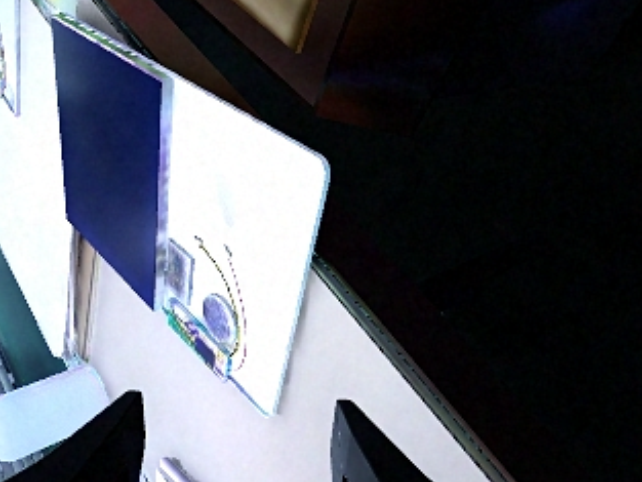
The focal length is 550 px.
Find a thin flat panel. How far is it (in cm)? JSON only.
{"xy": [89, 257], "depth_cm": 46.1}
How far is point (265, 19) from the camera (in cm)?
33.9
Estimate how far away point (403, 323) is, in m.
0.224
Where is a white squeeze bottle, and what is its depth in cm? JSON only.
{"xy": [33, 405], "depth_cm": 49.6}
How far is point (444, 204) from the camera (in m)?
1.038
